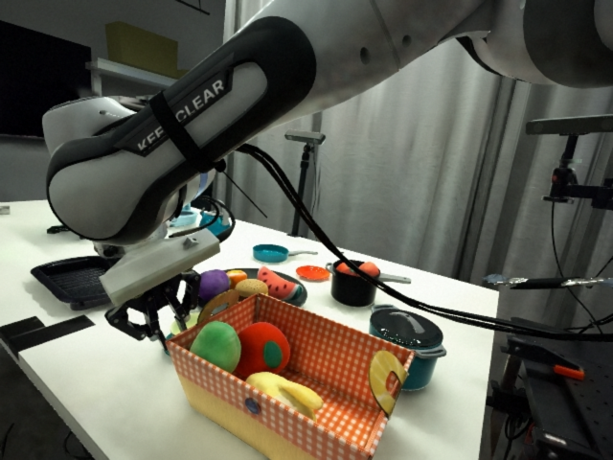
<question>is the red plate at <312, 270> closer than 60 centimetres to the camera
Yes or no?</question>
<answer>No</answer>
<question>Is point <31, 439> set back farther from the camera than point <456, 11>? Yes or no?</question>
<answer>Yes</answer>
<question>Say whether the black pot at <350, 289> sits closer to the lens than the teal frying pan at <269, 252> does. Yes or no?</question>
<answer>Yes</answer>
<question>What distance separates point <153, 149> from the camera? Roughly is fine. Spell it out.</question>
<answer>Twenty-four centimetres</answer>
